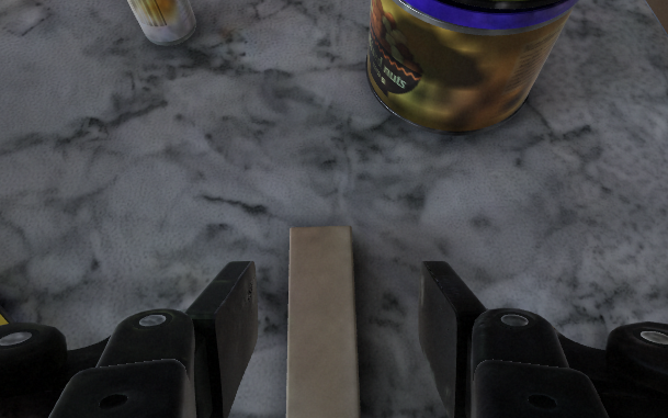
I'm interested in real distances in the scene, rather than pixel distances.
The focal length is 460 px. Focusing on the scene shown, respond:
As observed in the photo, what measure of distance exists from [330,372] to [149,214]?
10.8 centimetres

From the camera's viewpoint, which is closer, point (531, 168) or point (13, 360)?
point (13, 360)

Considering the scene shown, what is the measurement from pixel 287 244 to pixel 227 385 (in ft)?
0.363

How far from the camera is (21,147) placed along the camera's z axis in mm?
222

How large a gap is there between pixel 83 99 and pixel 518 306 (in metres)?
0.229

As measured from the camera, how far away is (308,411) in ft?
0.499

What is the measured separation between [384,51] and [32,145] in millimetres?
174

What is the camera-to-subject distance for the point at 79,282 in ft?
0.625

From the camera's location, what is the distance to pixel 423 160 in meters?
0.214

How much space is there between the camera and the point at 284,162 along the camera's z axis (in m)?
0.215

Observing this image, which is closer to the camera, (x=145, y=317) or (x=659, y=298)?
(x=145, y=317)

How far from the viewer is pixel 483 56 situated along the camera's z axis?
6.85 inches

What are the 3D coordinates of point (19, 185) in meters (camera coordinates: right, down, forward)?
(-0.146, -0.011, 0.212)

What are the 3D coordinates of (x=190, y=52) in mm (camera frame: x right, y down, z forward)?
(-78, -85, 248)

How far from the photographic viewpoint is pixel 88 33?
0.256 meters

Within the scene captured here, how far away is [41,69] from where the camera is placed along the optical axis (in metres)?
0.244

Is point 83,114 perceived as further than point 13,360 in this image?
Yes
